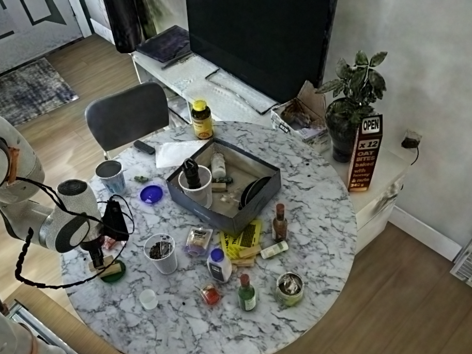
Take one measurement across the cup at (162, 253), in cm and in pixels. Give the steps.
Physical size: about 9.0 cm
Opposite edges: (146, 255), (175, 252)
Size in the image = sqrt((175 - 146)^2 + (255 - 252)^2) = 29 px
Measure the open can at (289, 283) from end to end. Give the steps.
Physical size: about 10.0 cm
Opposite edges: (286, 305), (292, 271)
Size in the image = sqrt((292 - 286)^2 + (305 - 271)^2) = 35 px
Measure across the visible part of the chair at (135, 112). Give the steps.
Physical size: about 42.5 cm
Opposite edges: (93, 135), (166, 97)
Size in the image = sqrt((166 - 93)^2 + (135 - 97)^2) = 82 px
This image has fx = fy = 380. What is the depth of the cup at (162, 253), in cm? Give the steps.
Distance from the camera = focal length * physical size / size in the image = 380 * 9.0 / 29 = 117.9 cm
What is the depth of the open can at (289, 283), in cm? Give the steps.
Distance from the camera = focal length * physical size / size in the image = 380 * 10.0 / 35 = 108.6 cm
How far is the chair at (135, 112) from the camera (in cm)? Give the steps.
Distance from the camera = focal length * physical size / size in the image = 380 * 42.5 / 82 = 197.0 cm
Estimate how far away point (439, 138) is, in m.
1.661
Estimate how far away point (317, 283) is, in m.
1.183
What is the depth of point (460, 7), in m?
1.306
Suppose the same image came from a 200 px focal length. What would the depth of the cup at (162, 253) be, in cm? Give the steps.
Distance from the camera = focal length * physical size / size in the image = 200 * 9.0 / 29 = 62.1 cm
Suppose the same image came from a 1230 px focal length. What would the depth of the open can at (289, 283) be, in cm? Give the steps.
Distance from the camera = focal length * physical size / size in the image = 1230 * 10.0 / 35 = 351.4 cm
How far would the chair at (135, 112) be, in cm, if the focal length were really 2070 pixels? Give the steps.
Distance from the camera = focal length * physical size / size in the image = 2070 * 42.5 / 82 = 1072.9 cm
